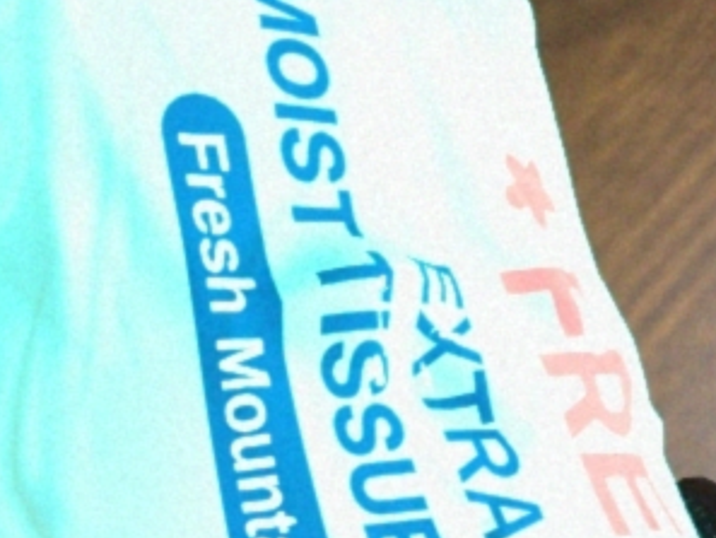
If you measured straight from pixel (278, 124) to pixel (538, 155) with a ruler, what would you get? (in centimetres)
1.9 centimetres

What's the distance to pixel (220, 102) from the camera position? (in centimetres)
8.1 centimetres

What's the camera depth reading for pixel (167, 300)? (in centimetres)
7.5 centimetres

